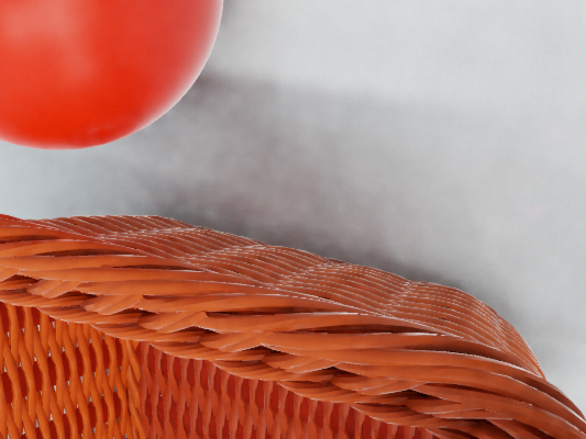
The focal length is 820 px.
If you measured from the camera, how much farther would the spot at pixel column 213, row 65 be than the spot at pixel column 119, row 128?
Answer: 1.8 inches
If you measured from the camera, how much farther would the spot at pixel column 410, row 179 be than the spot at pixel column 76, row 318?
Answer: 1.9 inches
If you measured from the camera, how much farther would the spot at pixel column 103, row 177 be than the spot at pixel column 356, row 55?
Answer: 2.3 inches
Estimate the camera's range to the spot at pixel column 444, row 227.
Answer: 9.3 inches
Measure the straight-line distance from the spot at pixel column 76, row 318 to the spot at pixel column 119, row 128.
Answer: 1.9 inches
